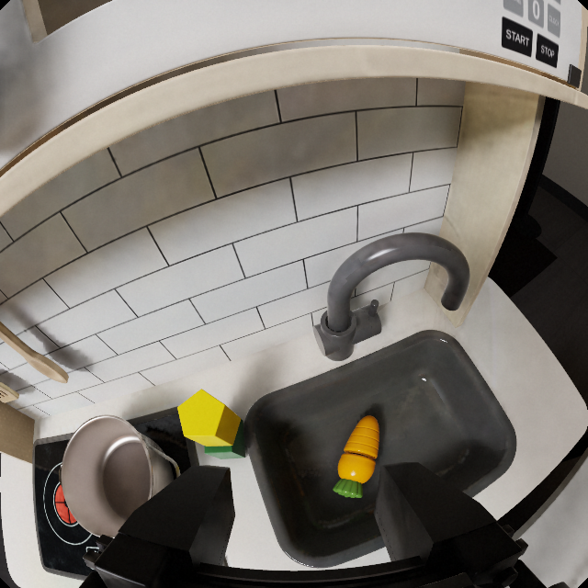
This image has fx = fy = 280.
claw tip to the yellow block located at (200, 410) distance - 136 millimeters
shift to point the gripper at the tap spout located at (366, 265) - 47 millimeters right, 90 millimeters up
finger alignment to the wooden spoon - 220 millimeters left, 3 millimeters up
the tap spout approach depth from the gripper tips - 111 millimeters
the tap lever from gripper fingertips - 205 millimeters
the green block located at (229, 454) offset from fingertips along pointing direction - 137 millimeters
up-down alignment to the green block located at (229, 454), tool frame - 67 millimeters down
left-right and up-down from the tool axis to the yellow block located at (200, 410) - 73 millimeters left, 17 millimeters down
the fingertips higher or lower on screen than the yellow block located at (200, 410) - lower
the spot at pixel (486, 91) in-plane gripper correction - 134 millimeters right, 212 millimeters up
